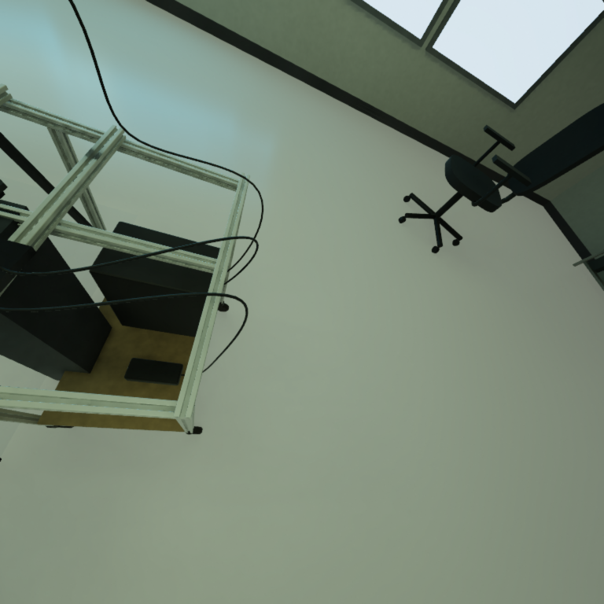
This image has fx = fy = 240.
In this picture, how far from the camera is the surface at <138, 152>, in millimeters? Number only.
=> 502
Looking at this photo, what's the depth of the surface at <113, 392>, in millimeters? Number only.
=> 674
Which object lies further away from the lens, the surface at <38, 237> or the surface at <76, 175>?
=> surface at <76, 175>
Which is farther away in this picture, the surface at <156, 427> or the surface at <135, 398>?
=> surface at <156, 427>
